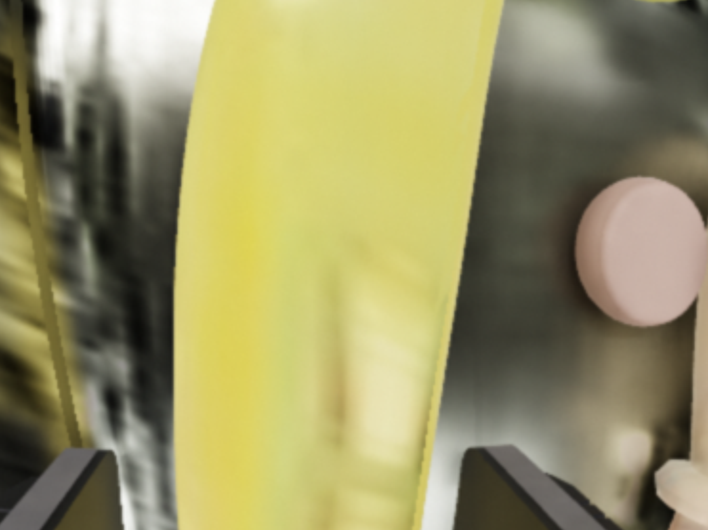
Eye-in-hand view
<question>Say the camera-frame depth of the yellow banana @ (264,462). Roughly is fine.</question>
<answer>approximately 0.06 metres</answer>
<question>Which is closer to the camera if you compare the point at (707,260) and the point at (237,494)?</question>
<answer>the point at (237,494)</answer>
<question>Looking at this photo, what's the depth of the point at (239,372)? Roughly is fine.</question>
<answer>approximately 0.06 metres</answer>
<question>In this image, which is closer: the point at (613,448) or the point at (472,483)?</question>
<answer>the point at (472,483)</answer>
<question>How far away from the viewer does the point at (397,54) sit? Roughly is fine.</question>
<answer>approximately 0.06 metres</answer>
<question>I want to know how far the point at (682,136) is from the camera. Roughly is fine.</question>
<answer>approximately 0.10 metres</answer>
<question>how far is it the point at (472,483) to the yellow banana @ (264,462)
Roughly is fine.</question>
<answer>approximately 0.04 metres</answer>
